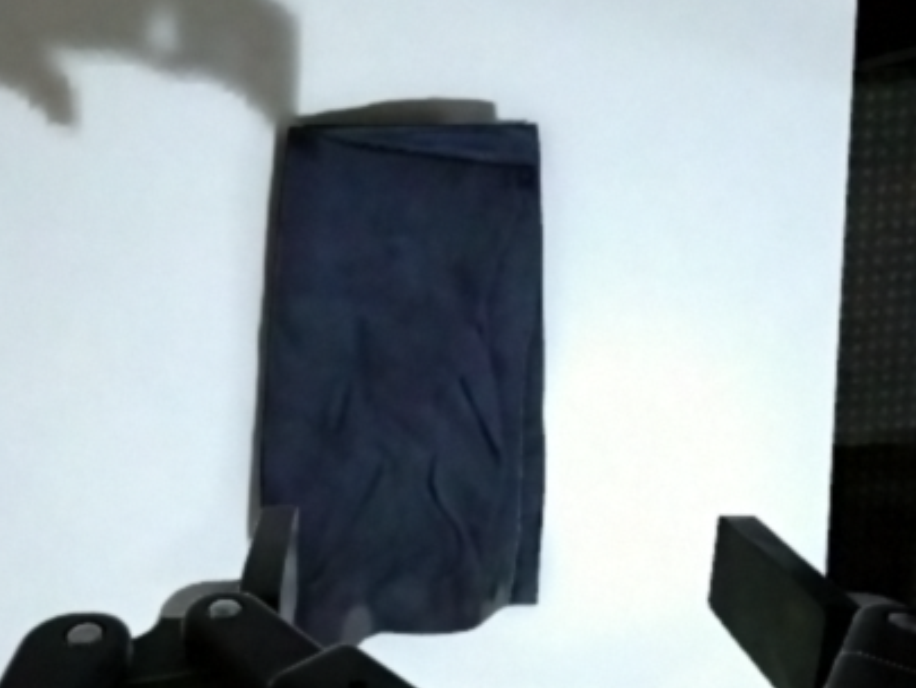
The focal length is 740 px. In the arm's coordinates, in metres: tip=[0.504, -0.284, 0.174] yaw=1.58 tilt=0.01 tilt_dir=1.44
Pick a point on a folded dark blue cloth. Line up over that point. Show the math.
Folded dark blue cloth: pixel (417, 485)
Where the gripper would land: (422, 351)
Offset right in the picture ~ 0.000 m
Offset up in the picture ~ -0.065 m
Picture right, in the arm's axes = (cos(yaw), sin(yaw)) = (cos(1.58), sin(1.58)) = (-0.009, 1.000)
Picture up, in the arm's axes = (-sin(yaw), cos(yaw)) = (-1.000, -0.009)
Move = offset right * picture right + offset up * picture up = 0.000 * (-0.009, 1.000) + (-0.065) * (-1.000, -0.009) = (0.065, 0.001) m
New position = tip + move = (0.504, -0.284) + (0.065, 0.001) = (0.569, -0.283) m
Distance to move = sqrt(0.065**2 + 0.001**2) = 0.065 m
Already lined up (within 0.02 m)? 0.065 >= 0.02, so no
